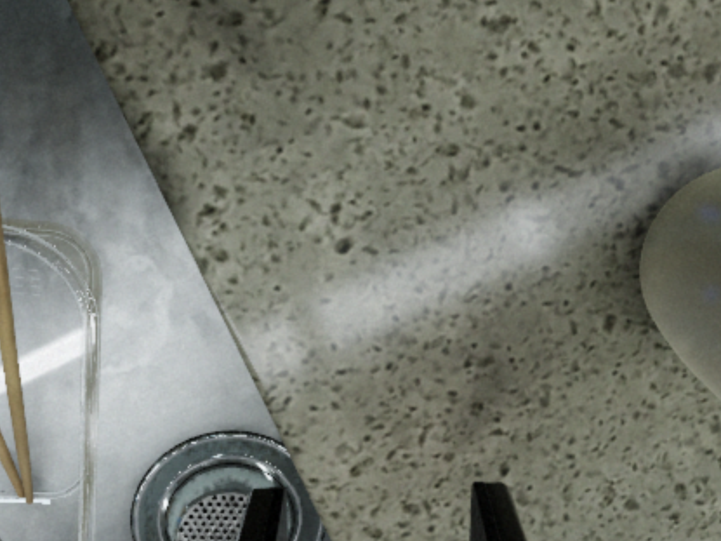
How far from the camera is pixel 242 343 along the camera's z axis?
0.803 feet

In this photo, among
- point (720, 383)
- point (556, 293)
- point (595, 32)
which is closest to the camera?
point (720, 383)

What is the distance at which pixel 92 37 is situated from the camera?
0.215 metres

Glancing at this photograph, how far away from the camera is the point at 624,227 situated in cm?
25.3

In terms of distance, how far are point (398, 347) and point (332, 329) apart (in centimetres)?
2.4

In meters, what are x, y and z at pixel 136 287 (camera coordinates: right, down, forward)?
(-0.121, 0.009, 0.395)

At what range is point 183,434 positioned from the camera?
420 millimetres

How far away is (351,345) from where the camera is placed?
250mm

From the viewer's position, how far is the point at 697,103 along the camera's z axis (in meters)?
0.246

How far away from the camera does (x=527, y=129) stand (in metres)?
0.240

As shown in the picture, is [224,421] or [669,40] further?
[224,421]

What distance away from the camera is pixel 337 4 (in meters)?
0.222

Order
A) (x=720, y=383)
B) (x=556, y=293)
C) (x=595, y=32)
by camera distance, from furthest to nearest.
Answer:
(x=556, y=293) → (x=595, y=32) → (x=720, y=383)

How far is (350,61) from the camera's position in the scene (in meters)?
0.227

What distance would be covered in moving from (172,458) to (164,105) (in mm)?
257

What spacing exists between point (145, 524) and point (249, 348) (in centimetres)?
23.7

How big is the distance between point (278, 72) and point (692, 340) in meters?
0.146

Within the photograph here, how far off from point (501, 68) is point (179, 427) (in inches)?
11.14

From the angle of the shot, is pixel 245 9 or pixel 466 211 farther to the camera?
pixel 466 211

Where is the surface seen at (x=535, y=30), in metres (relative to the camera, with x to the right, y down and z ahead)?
(0.056, -0.077, 0.232)

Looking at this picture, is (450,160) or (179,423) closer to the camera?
(450,160)

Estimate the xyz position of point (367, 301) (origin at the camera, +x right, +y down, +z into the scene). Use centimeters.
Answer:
(0.2, 1.1, 24.7)
